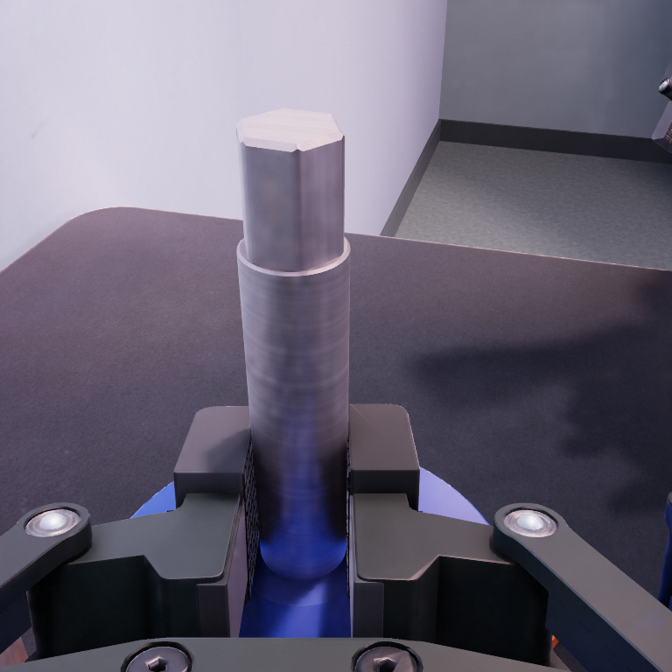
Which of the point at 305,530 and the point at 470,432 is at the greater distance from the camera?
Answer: The more distant is the point at 470,432.
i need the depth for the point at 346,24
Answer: Estimated at 58 in.
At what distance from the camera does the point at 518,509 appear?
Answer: Roughly 3 in from the viewpoint.
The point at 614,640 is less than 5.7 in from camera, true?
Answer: Yes
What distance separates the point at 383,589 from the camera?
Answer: 3 in from the camera.
